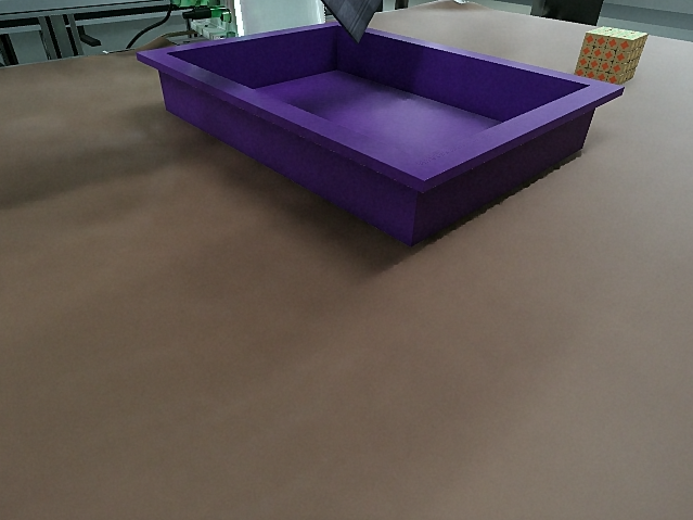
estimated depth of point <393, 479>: 19.5 centimeters
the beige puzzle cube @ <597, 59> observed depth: 64.8 centimeters
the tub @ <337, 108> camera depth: 54.1 centimeters
